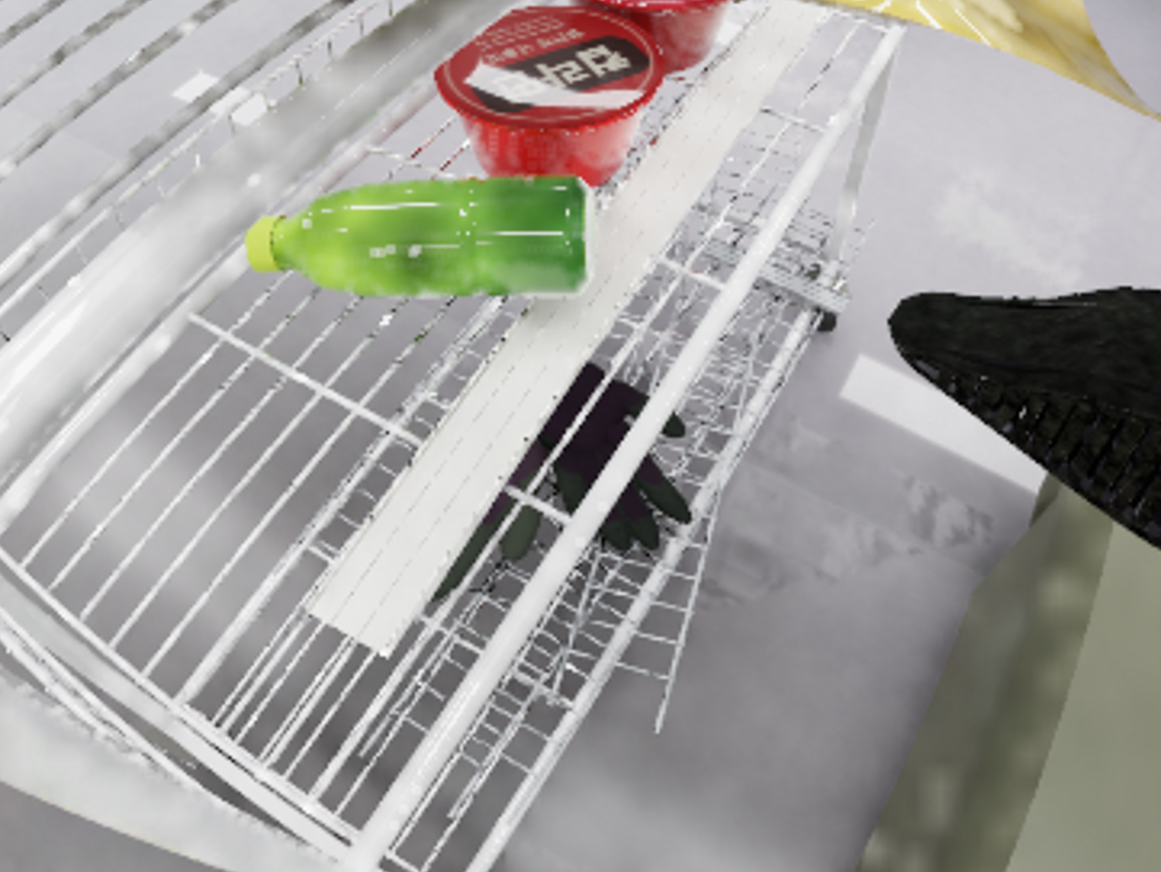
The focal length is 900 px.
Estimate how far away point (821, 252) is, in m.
0.864
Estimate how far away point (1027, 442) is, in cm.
10.7
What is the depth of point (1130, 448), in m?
0.093
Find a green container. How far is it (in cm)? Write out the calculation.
Pixel: (538, 217)
Opposite edges: (420, 180), (422, 295)
Size in pixels = √((422 - 420)² + (295 - 180)²) = 115 px
Real size ≈ 5.6 cm
Depth = focal length · real size / size in pixels = 900 · 5.6 / 115 = 43.8 cm
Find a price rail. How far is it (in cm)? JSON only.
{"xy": [410, 548], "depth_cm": 37.0}
